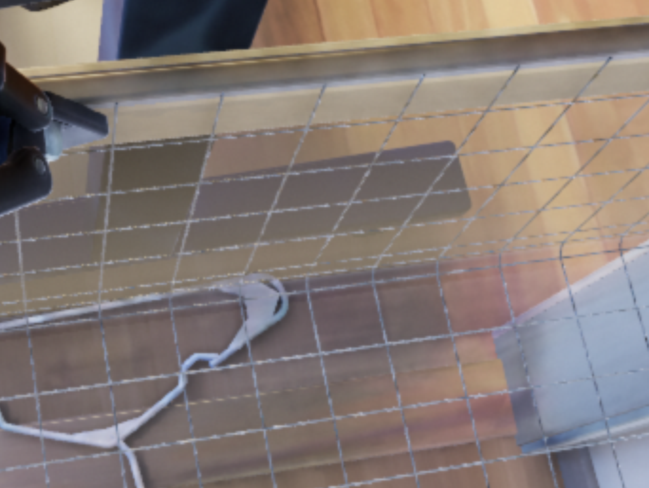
What's the distance from my viewpoint to pixel (x=129, y=38) in mm? -> 527 mm
How much more distant than pixel (x=370, y=200) is pixel (x=99, y=8) in mm? -> 668 mm
What's the spatial distance between pixel (x=129, y=38) and pixel (x=21, y=200) in mm? -> 301 mm
Of pixel (x=21, y=200) and pixel (x=302, y=8), which is a longer way from the camera? -> pixel (x=302, y=8)
Tell me the distance from the camera to pixel (x=579, y=40). Give it in mm. -> 360 mm
Find the real distance, not the image one, between pixel (x=370, y=200) and pixel (x=99, y=8). Give it in mm. -> 762 mm
depth of pixel (x=312, y=71)
Give it in mm. -> 329 mm
